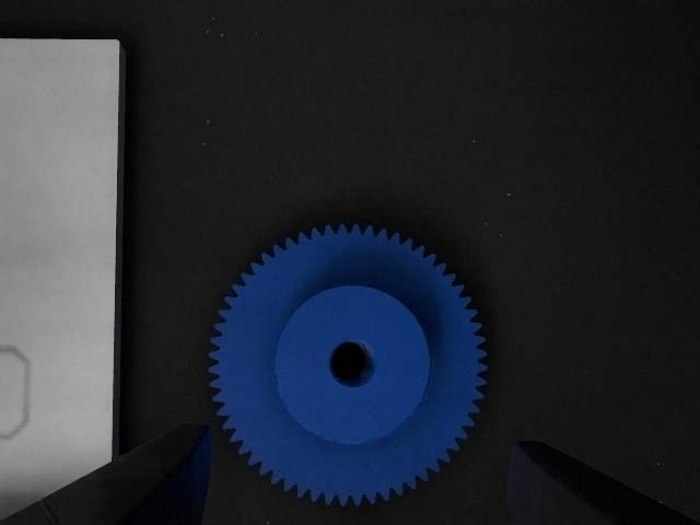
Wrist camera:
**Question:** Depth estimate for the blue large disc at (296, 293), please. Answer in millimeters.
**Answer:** Approximately 159 mm.

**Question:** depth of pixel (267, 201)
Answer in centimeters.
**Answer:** Around 17.1 cm.

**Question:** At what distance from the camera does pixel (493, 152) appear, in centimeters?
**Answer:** That's 17.6 cm.

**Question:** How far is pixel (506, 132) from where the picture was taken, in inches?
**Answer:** It's 7.0 in away.

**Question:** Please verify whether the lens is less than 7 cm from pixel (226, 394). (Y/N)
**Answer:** N.

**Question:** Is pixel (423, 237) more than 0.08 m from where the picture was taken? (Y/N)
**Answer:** Y.

